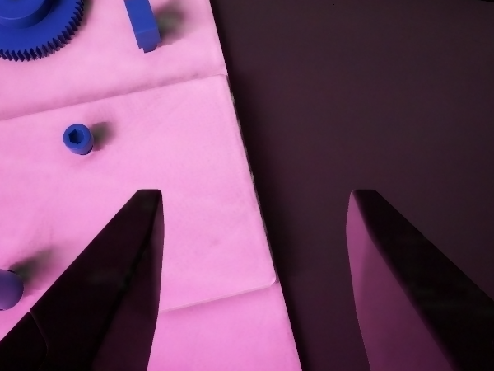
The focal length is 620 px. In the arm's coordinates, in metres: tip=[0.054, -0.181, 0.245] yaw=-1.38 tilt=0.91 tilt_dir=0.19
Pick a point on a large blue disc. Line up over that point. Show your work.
Large blue disc: at (22, 2)
Where the gripper would land: (241, 295)
Gap right in the picture ~ -0.112 m
Gap up in the picture ~ 0.145 m
Picture right, in the arm's axes = (cos(yaw), sin(yaw)) = (cos(-1.38), sin(-1.38)) = (0.190, -0.982)
Picture up, in the arm's axes = (-sin(yaw), cos(yaw)) = (0.982, 0.190)
Move = gap right * picture right + gap up * picture up = -0.112 * (0.190, -0.982) + 0.145 * (0.982, 0.190) = (0.121, 0.138) m
Target = tip + move = (0.054, -0.181) + (0.121, 0.138) = (0.175, -0.043) m
Length of the move = sqrt(0.121**2 + 0.138**2) = 0.184 m
Lined up before the move (within 0.02 m)? 0.184 >= 0.02, so no
